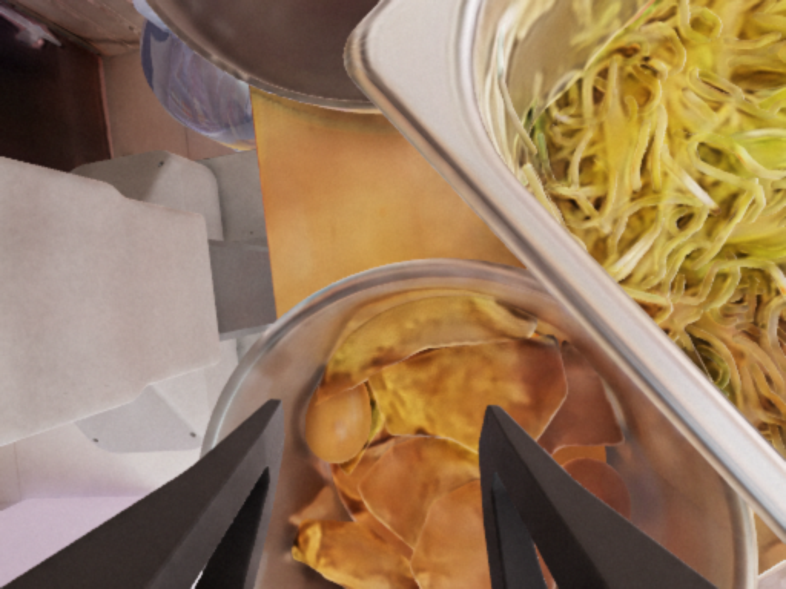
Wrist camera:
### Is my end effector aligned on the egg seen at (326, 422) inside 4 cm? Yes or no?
no

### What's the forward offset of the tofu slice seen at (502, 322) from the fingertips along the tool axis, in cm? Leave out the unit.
11.1

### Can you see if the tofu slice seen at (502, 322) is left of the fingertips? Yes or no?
no

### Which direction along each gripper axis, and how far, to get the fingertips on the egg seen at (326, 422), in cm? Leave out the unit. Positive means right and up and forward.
-3.4, -10.0, 10.1

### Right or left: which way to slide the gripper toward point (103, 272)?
left

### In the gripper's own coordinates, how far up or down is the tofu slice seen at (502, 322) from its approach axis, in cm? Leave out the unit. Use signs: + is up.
-4.4

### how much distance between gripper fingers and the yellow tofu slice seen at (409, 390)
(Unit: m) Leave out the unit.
0.131

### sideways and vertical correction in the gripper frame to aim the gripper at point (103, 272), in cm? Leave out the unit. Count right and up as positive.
-22.9, -9.1

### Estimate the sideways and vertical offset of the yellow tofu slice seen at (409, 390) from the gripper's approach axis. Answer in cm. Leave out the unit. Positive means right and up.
0.9, -8.0

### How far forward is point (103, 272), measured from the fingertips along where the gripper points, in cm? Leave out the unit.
25.1

